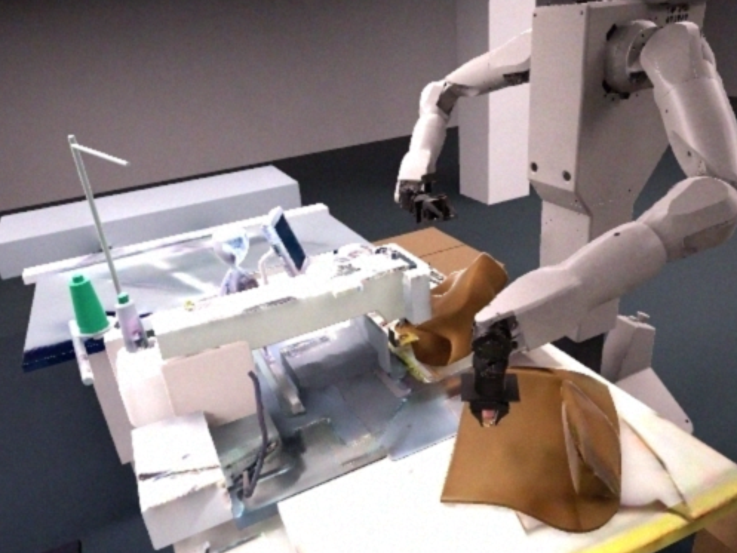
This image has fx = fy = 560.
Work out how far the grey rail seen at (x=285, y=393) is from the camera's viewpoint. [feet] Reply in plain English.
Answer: 4.0 feet or so.
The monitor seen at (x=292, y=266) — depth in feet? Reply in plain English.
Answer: Maybe 5.5 feet.
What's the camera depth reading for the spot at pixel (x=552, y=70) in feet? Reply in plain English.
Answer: Its depth is about 4.4 feet.
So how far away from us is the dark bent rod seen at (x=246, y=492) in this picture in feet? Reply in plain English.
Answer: Its depth is about 3.3 feet.
